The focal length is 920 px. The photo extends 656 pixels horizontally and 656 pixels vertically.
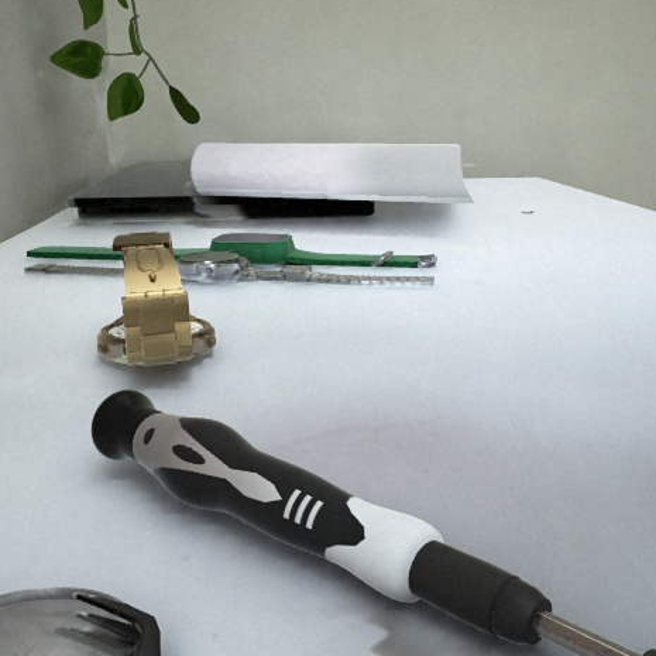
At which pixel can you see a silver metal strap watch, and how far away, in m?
[216, 268], 0.480 m

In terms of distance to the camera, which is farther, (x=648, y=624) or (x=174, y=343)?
(x=174, y=343)

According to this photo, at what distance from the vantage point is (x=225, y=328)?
1.268 feet

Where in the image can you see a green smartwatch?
[278,250]

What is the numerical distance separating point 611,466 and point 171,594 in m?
0.12

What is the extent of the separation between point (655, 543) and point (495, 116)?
39.63 inches

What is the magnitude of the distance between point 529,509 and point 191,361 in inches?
6.30

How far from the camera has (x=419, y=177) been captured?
2.063ft

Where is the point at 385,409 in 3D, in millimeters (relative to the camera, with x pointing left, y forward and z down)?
(-18, 280, 25)

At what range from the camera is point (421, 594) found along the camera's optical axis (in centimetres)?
16.4

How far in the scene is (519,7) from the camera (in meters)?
1.11

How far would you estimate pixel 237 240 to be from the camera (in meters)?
0.54

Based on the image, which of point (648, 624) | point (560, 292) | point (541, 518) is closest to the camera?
point (648, 624)

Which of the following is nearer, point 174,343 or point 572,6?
point 174,343

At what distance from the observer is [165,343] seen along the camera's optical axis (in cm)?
29.5

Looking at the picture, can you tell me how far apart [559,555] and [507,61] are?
1024 mm

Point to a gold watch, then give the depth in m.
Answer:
(164, 302), 0.290 m

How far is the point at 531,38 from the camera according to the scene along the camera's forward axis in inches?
44.15

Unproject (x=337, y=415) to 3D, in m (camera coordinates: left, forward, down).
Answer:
(-0.003, 0.276, 0.026)

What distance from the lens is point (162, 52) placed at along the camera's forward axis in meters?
1.11
